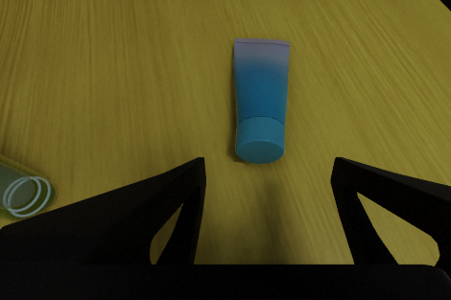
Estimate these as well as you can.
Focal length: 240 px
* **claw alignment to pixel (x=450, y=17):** right 8 inches and up 2 inches
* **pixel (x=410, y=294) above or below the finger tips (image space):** below
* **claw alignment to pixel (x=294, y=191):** right 1 inch and down 2 inches
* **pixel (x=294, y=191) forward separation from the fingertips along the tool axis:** 2 inches
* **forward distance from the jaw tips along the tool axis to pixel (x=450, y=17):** 8 inches
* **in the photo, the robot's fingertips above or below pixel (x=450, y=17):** below
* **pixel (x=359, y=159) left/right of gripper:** right
